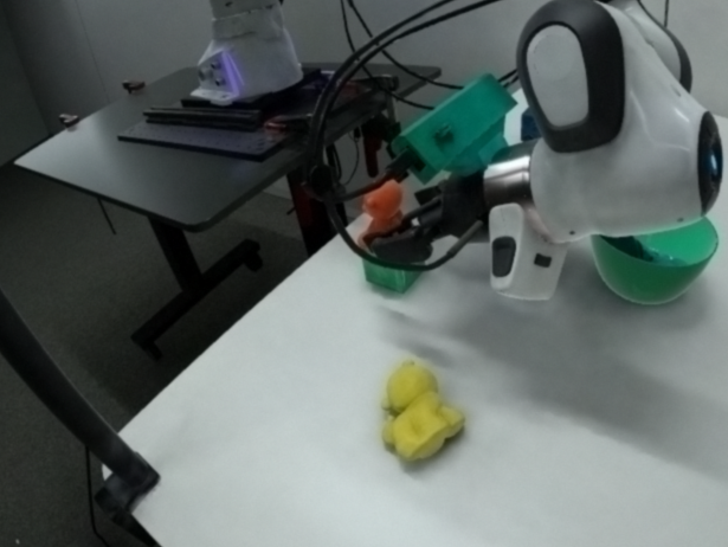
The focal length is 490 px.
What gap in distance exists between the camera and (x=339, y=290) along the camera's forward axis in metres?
0.590

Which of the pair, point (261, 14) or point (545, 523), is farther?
point (261, 14)

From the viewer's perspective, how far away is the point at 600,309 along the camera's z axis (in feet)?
1.632

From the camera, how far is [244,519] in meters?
0.378

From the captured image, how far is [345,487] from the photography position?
1.282 feet

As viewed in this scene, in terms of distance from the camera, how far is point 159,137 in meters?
0.811

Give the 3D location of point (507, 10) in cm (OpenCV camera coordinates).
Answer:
(34.1, -65.2, 105.8)

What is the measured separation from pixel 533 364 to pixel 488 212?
0.168 meters

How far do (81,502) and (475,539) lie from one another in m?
1.195

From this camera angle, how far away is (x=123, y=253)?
1991mm

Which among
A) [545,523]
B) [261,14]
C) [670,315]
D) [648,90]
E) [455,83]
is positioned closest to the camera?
[648,90]

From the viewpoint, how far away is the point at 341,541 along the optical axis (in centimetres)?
35.2

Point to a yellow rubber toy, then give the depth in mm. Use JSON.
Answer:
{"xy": [419, 438], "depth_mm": 383}

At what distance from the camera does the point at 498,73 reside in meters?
1.184

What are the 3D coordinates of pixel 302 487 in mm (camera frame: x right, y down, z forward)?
(-55, 184, 396)

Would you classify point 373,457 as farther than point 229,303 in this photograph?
No

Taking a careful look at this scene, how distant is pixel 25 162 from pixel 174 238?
19.83 inches

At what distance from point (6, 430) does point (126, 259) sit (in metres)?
0.889
